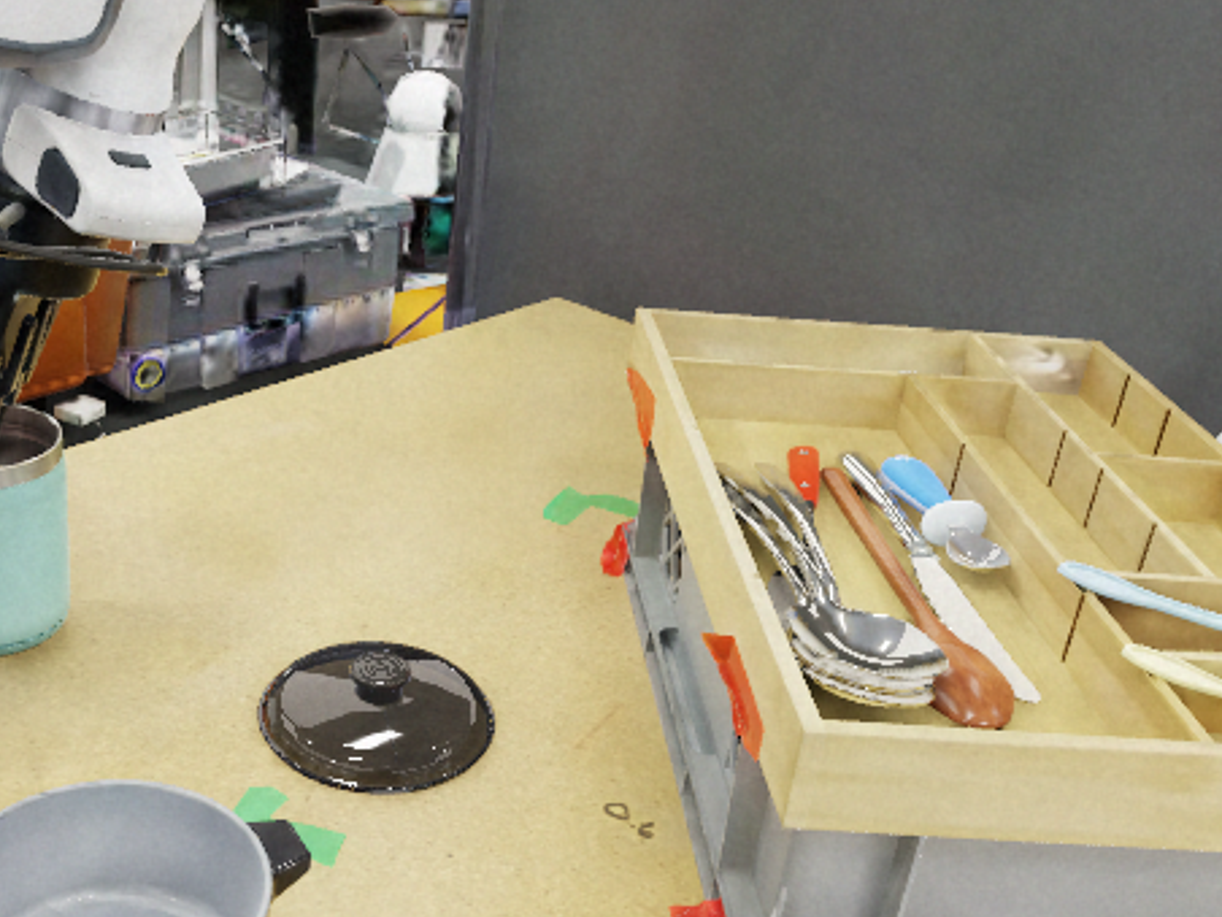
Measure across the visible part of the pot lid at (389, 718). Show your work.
Actual size ~ 12.2 cm
Endpoints: (256, 718), (494, 718)
Size in pixels = 494 - 256 = 238 px
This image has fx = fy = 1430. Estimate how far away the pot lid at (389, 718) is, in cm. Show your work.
Distance from the camera = focal length * actual size / size in pixels = 1430 * 12.2 / 238 = 73.3 cm
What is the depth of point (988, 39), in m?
1.079
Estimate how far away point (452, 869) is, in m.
0.651
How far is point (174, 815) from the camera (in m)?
0.596
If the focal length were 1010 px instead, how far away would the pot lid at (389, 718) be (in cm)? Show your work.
Distance from the camera = focal length * actual size / size in pixels = 1010 * 12.2 / 238 = 51.8 cm
